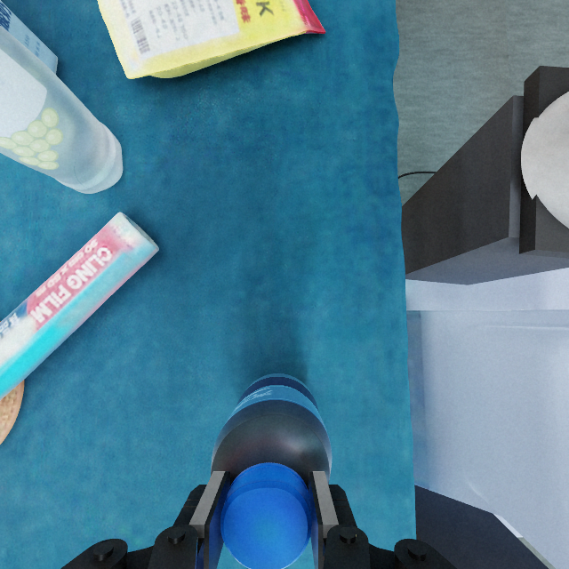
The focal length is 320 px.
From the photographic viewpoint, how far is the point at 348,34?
12.48 inches

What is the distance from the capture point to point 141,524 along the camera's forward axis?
0.277 m

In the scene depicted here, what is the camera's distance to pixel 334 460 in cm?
27.8

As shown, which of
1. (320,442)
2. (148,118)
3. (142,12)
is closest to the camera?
(320,442)

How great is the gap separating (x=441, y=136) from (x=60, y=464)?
50.20 inches

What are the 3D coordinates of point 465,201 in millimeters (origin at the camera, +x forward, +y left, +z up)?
(381, -215, 99)

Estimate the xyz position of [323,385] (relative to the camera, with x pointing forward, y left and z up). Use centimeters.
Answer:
(28.5, -3.4, -9.0)

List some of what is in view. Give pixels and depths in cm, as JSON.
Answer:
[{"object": "plastic food wrap roll", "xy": [72, 282], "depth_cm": 25.7}, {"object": "bottle", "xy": [44, 112], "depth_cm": 20.3}]

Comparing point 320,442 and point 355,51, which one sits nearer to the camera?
point 320,442

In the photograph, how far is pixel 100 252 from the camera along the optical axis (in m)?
0.260

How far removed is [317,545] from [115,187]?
32.2 centimetres

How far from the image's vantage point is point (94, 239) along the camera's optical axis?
0.264 metres

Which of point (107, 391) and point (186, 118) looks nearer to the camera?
point (107, 391)

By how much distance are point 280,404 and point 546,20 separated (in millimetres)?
1653

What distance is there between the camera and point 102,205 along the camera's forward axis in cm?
30.6

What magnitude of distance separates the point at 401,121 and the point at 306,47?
92.7 cm

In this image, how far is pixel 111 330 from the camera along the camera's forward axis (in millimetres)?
294

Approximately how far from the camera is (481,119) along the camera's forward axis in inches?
42.95
